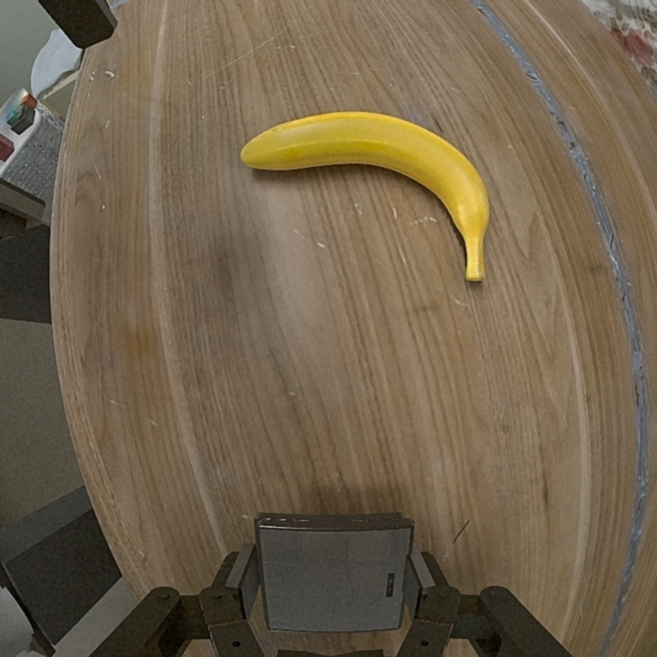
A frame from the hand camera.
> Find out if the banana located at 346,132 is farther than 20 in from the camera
No
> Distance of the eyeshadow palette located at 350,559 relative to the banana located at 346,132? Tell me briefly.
Around 8.8 in.
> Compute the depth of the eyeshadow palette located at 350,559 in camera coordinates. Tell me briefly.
The depth is 4.7 in.
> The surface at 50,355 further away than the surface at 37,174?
Yes
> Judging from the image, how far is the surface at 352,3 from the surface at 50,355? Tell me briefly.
Approximately 60.8 in.
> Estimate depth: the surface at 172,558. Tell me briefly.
7.6 in or so.
